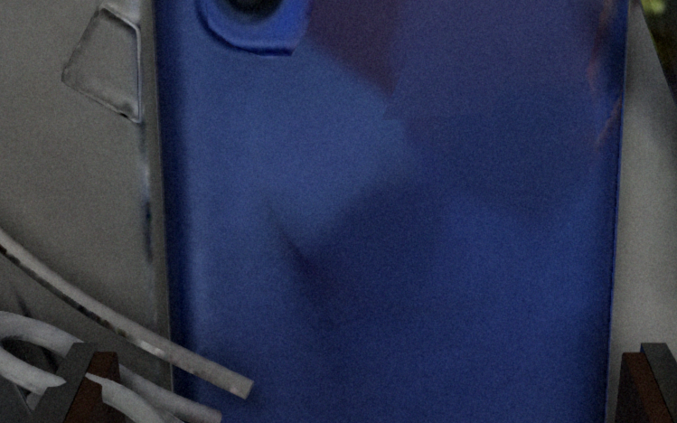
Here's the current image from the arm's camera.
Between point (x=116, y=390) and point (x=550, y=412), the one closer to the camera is point (x=116, y=390).
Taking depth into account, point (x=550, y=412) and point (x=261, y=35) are eight centimetres apart.
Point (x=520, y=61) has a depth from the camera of seventeen centimetres.
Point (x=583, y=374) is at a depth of nineteen centimetres.
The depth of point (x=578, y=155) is eighteen centimetres.
